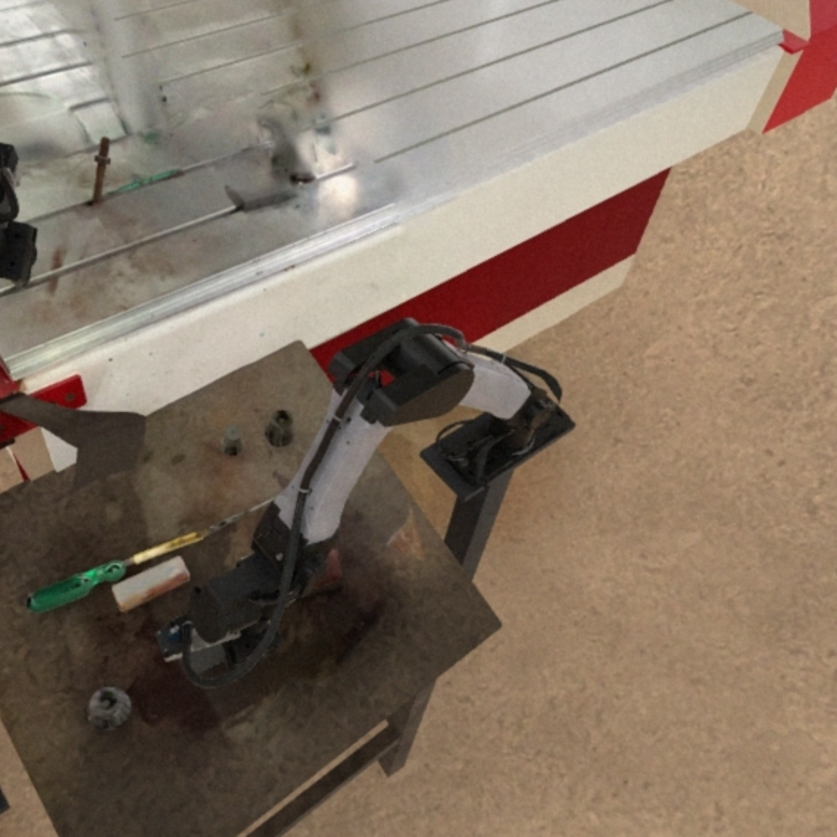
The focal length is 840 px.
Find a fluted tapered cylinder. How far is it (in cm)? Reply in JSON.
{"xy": [106, 715], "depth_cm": 99.1}
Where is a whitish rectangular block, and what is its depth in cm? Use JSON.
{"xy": [164, 581], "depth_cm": 110.1}
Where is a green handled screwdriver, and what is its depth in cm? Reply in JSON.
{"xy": [40, 596], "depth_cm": 105.7}
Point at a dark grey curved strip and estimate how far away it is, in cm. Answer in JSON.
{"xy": [122, 442], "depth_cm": 101.8}
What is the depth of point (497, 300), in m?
2.07
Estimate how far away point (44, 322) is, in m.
1.05
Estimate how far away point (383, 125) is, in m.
1.42
